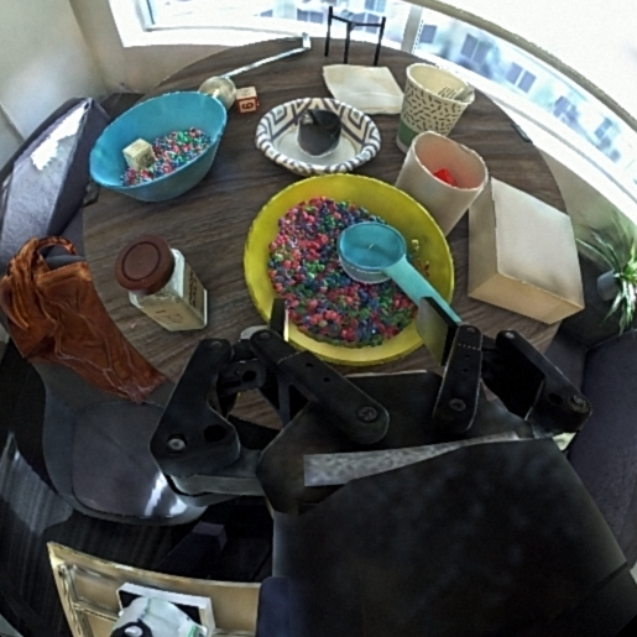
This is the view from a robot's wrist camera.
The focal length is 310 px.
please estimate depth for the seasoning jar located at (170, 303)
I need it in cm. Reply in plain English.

The camera is separated from the seasoning jar located at (170, 303) by 21.2 cm.

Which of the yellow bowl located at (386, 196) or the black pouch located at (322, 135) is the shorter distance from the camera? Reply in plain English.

Between the yellow bowl located at (386, 196) and the black pouch located at (322, 135), the one that comes first in depth is the yellow bowl.

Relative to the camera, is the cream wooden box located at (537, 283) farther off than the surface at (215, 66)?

no

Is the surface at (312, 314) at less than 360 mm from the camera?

yes

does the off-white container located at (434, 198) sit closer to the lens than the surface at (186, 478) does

no

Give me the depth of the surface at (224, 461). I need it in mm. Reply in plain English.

Seen from the camera, the surface at (224, 461) lies at a depth of 73 mm.

